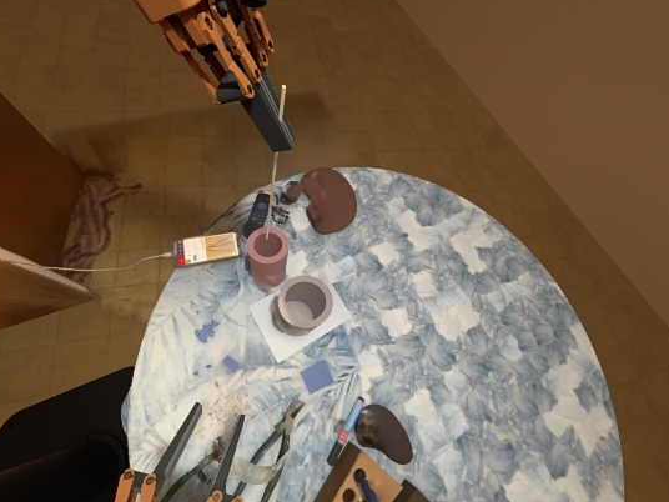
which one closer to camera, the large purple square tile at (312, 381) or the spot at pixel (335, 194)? large purple square tile at (312, 381)
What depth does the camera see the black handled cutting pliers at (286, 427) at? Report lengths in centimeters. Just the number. 51.3
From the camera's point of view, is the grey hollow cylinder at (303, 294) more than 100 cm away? no
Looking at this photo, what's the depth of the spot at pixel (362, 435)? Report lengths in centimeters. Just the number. 54.1
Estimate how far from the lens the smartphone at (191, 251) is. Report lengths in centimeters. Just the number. 63.7
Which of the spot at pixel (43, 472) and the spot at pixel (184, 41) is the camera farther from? spot at pixel (43, 472)
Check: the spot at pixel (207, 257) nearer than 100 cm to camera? yes
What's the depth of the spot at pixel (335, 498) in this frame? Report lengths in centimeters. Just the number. 44.0
